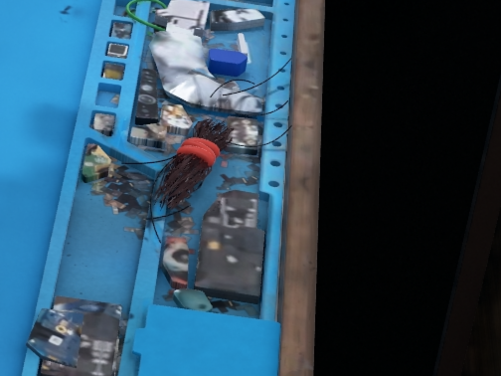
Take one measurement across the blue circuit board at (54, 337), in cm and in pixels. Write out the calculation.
Actual span ≈ 1.9 cm
Edge pixels: (29, 334), (80, 340)
Span in pixels = sqrt((80 - 29)^2 + (340 - 334)^2) = 51 px
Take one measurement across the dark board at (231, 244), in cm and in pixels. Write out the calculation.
Actual span ≈ 2.6 cm
Edge pixels: (200, 241), (263, 249)
Span in pixels = sqrt((263 - 200)^2 + (249 - 241)^2) = 64 px
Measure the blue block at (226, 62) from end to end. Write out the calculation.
Actual span ≈ 1.8 cm
Edge pixels: (207, 60), (246, 65)
Span in pixels = sqrt((246 - 207)^2 + (65 - 60)^2) = 39 px
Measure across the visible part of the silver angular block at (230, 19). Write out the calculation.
Actual span ≈ 2.7 cm
Edge pixels: (209, 19), (264, 19)
Span in pixels = 264 - 209 = 55 px
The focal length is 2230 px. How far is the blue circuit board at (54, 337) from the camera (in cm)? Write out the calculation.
Depth = focal length * actual span / span in pixels = 2230 * 1.9 / 51 = 83.1 cm
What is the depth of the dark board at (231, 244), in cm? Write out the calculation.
Depth = focal length * actual span / span in pixels = 2230 * 2.6 / 64 = 90.6 cm
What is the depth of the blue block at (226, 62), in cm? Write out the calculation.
Depth = focal length * actual span / span in pixels = 2230 * 1.8 / 39 = 102.9 cm
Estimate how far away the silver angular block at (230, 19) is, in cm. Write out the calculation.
Depth = focal length * actual span / span in pixels = 2230 * 2.7 / 55 = 109.5 cm
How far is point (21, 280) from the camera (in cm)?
86.6
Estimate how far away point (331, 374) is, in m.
1.453
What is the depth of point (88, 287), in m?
0.868
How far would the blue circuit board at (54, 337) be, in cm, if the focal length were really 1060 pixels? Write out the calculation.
Depth = focal length * actual span / span in pixels = 1060 * 1.9 / 51 = 39.5 cm
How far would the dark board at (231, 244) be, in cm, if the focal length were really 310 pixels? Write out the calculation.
Depth = focal length * actual span / span in pixels = 310 * 2.6 / 64 = 12.6 cm
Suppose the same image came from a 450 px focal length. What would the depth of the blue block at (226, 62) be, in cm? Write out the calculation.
Depth = focal length * actual span / span in pixels = 450 * 1.8 / 39 = 20.8 cm
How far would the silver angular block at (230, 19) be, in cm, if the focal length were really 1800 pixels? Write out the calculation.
Depth = focal length * actual span / span in pixels = 1800 * 2.7 / 55 = 88.4 cm
